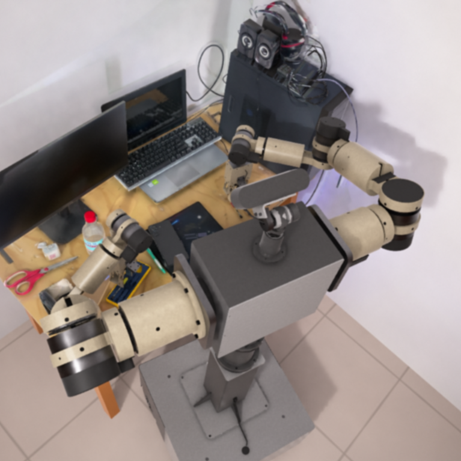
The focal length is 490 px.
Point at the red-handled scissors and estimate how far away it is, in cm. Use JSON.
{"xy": [31, 274], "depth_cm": 153.7}
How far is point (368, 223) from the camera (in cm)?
120.4
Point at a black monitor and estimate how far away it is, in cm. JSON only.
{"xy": [80, 166], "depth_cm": 151.0}
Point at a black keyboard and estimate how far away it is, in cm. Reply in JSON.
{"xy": [196, 130], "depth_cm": 193.7}
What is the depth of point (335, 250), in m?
1.087
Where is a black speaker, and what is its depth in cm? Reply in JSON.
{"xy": [265, 45], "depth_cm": 162.6}
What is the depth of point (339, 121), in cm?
142.3
